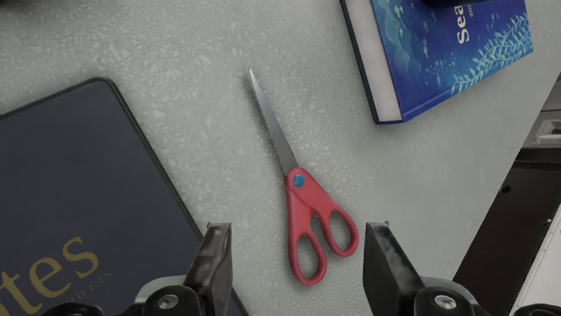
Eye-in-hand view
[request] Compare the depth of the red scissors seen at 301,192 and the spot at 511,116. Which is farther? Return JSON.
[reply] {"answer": "spot at 511,116"}
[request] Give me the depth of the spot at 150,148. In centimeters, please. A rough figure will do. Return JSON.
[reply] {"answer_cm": 24}
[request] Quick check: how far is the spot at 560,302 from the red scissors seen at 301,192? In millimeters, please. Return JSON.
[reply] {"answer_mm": 1308}
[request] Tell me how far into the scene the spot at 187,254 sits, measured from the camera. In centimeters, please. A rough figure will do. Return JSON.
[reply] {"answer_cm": 25}
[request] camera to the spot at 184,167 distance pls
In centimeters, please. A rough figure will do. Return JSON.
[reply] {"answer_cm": 26}
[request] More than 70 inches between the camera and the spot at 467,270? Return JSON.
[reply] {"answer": false}
